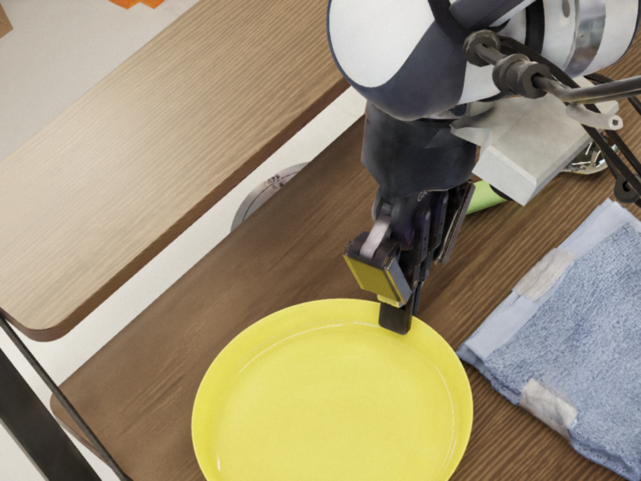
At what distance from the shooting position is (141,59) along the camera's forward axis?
4.285 feet

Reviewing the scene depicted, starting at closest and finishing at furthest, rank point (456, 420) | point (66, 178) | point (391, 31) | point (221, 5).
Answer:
point (391, 31), point (456, 420), point (66, 178), point (221, 5)

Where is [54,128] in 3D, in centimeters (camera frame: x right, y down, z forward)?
(-19.1, -8.0, 127.5)

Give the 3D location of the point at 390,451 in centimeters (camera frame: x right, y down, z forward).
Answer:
(4.5, 13.7, 115.5)

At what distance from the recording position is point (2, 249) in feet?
3.980

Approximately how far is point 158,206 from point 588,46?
14.39 inches

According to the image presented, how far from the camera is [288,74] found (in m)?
1.277

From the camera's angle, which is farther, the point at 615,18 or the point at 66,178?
the point at 66,178

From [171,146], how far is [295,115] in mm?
90

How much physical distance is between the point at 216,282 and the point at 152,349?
0.073 meters

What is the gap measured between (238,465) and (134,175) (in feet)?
0.720

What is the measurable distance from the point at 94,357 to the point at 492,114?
1.260 ft

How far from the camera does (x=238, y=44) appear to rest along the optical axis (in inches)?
51.26

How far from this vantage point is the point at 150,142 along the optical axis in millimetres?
1255

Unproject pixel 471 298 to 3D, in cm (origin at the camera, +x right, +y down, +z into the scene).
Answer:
(11.0, 4.2, 130.0)

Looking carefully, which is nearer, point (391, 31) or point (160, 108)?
point (391, 31)

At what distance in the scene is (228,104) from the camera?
49.89 inches

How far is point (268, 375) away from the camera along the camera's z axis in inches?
47.41

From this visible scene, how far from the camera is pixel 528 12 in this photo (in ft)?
3.064

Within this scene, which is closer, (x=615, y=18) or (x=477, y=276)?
(x=615, y=18)

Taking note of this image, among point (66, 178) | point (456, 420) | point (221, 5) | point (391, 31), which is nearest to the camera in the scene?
point (391, 31)

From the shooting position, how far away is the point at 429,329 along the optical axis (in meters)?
1.191

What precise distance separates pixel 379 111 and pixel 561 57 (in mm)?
164
